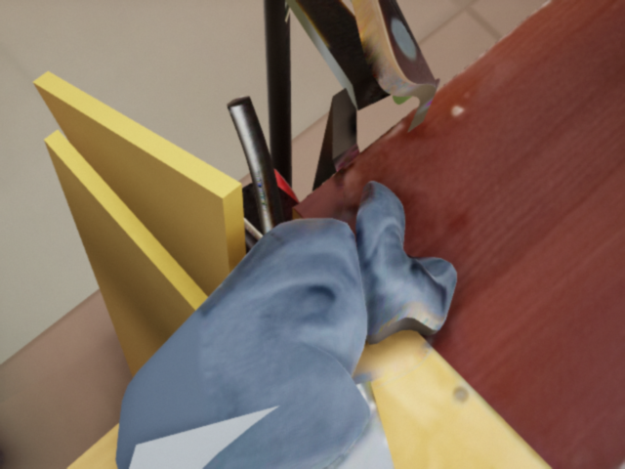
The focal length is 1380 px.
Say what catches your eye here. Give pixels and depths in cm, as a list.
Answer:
- blue-gray cloth [312,296]: 80.7 cm

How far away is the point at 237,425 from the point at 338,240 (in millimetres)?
139

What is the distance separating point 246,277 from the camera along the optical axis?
2.725 ft

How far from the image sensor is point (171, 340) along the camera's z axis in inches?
32.28

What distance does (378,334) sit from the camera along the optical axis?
829 mm

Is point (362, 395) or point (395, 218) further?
point (395, 218)

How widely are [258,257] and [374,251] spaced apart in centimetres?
7.0

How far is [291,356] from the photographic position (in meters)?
0.781

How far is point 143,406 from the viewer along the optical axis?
78.9 centimetres

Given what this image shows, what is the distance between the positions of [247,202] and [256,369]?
49.3 cm

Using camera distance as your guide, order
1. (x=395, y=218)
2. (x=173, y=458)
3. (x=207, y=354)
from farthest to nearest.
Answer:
(x=395, y=218) → (x=207, y=354) → (x=173, y=458)

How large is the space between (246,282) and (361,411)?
118 millimetres

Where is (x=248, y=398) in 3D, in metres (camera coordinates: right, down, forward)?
(-0.036, 0.091, 0.769)

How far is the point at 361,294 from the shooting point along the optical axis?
0.824m

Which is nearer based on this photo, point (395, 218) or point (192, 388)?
point (192, 388)

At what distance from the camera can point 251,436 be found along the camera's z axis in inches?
29.67

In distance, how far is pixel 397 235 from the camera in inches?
33.36

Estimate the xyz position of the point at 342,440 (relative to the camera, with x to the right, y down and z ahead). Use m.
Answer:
(0.016, 0.112, 0.751)
